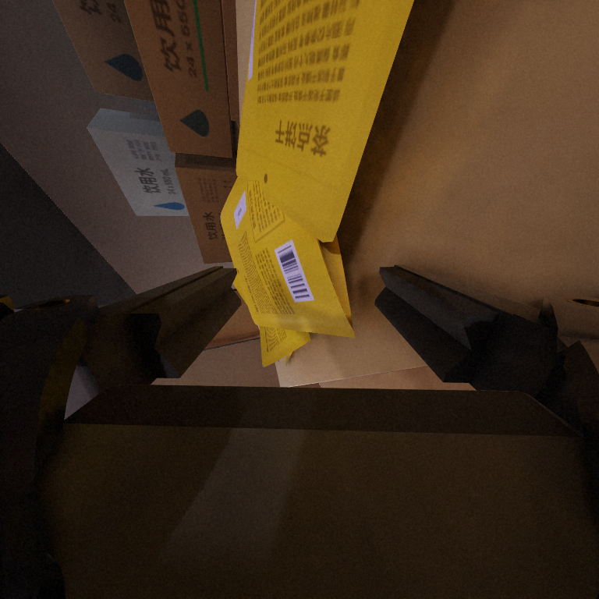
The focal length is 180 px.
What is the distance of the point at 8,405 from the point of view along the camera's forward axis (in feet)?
0.051

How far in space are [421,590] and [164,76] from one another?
2.997 ft

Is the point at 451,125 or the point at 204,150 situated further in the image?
the point at 204,150

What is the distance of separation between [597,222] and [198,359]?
1.167m

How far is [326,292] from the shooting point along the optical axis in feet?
0.372

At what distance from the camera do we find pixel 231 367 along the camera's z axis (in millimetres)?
990

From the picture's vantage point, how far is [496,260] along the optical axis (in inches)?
2.65

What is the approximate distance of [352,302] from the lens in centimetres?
15.3

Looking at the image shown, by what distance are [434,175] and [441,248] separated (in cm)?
3.3

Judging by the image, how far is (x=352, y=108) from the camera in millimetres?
63

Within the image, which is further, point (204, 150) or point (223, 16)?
point (204, 150)

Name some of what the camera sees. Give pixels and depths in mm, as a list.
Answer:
- brown carton [175,76]: 528 mm

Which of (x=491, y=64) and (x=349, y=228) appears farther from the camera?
(x=349, y=228)

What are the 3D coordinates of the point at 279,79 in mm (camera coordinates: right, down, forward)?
(-10, -108, 90)

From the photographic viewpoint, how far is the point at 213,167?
0.747m

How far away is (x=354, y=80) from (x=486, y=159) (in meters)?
0.054

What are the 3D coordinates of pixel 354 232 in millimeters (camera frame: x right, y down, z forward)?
(41, -51, 138)

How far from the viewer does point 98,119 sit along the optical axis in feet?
3.020
